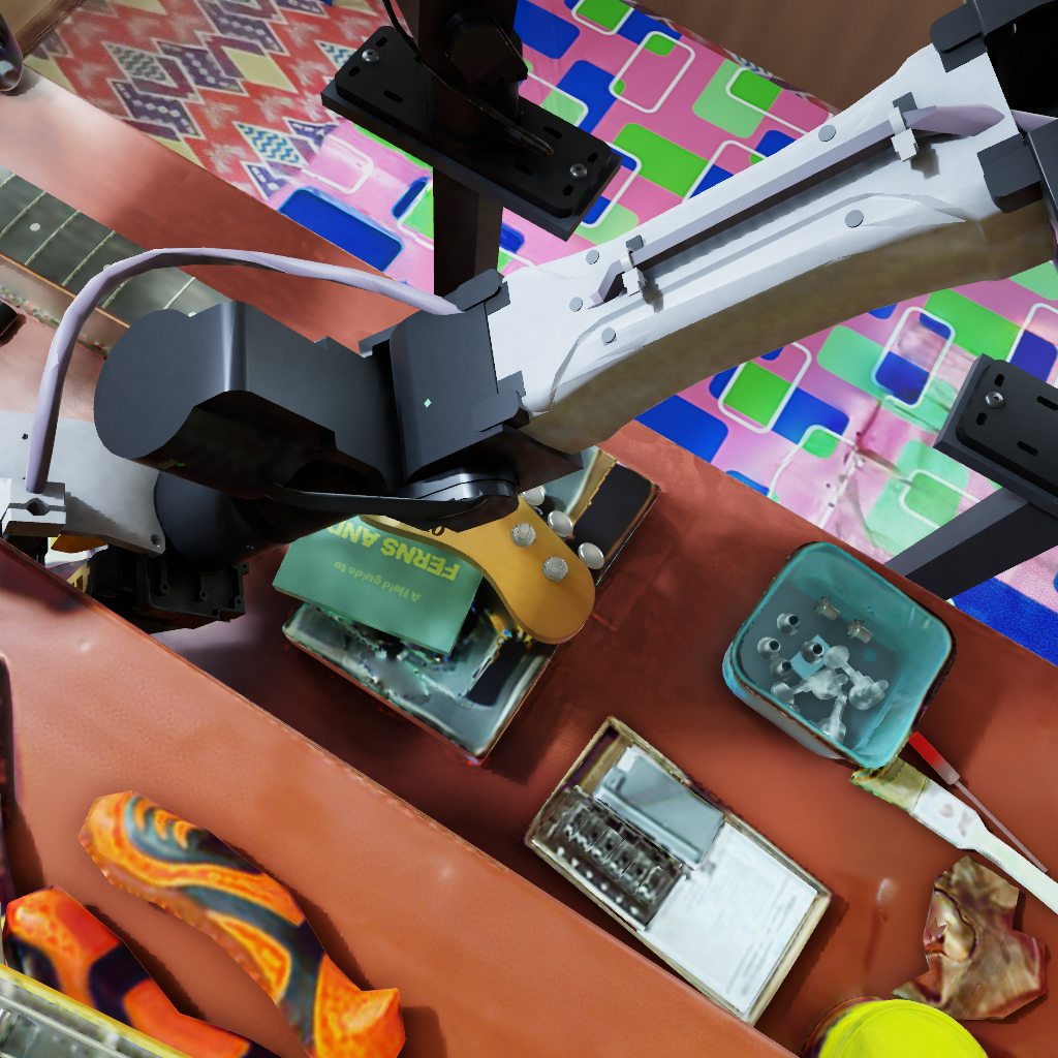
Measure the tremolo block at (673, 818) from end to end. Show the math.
Physical span: about 6.9 cm
Edge pixels: (607, 772), (711, 845)
Apparent span = sqrt((711 - 607)^2 + (845 - 772)^2) = 127 px
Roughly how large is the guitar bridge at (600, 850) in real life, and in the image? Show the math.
Physical span: about 7.7 cm
Edge pixels: (553, 812), (664, 903)
Apparent span = sqrt((664 - 553)^2 + (903 - 812)^2) = 144 px
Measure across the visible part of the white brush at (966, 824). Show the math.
Physical span: about 2.4 cm
Edge pixels: (954, 845), (975, 811)
Apparent span = sqrt((975 - 954)^2 + (845 - 811)^2) = 40 px
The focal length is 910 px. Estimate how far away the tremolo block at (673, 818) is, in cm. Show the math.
Depth = focal length * physical span / apparent span = 910 * 6.9 / 127 = 49.4 cm
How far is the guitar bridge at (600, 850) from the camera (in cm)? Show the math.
Depth = focal length * physical span / apparent span = 910 * 7.7 / 144 = 48.7 cm
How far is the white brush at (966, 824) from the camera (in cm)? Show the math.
Depth = focal length * physical span / apparent span = 910 * 2.4 / 40 = 54.6 cm
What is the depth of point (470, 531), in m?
0.50
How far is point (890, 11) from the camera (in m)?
1.60
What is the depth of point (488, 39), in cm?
53.7
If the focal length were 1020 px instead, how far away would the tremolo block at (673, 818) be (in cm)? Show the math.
Depth = focal length * physical span / apparent span = 1020 * 6.9 / 127 = 55.4 cm
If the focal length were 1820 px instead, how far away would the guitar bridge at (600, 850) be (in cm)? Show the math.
Depth = focal length * physical span / apparent span = 1820 * 7.7 / 144 = 97.3 cm
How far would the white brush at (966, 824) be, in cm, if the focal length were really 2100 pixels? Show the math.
Depth = focal length * physical span / apparent span = 2100 * 2.4 / 40 = 126.0 cm
